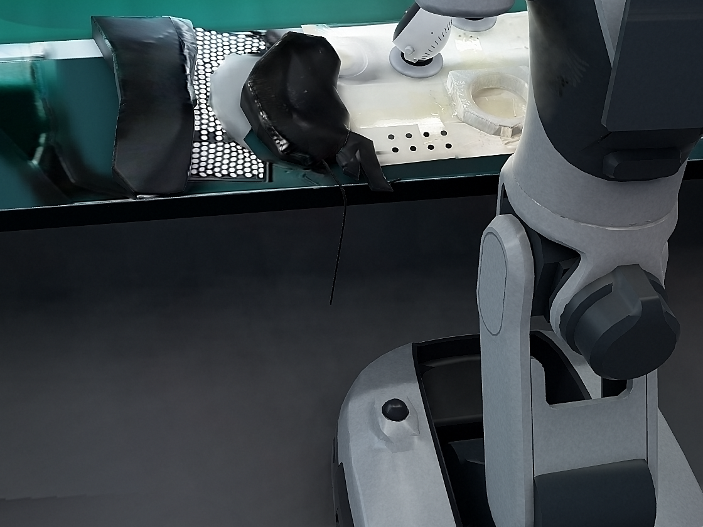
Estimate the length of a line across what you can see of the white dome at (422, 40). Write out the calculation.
Actual size ≈ 9.0 cm
Endpoints: (393, 34), (444, 46)
Apparent size = √((444 - 393)² + (46 - 34)²) = 52 px
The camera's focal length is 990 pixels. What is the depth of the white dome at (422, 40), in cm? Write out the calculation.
Distance from the camera = focal length · actual size / apparent size = 990 · 9.0 / 52 = 171.3 cm
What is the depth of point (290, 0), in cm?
186.2
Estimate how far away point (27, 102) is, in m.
1.632
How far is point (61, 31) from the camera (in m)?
1.760
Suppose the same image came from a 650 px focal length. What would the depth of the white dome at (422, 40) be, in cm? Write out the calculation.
Distance from the camera = focal length · actual size / apparent size = 650 · 9.0 / 52 = 112.5 cm
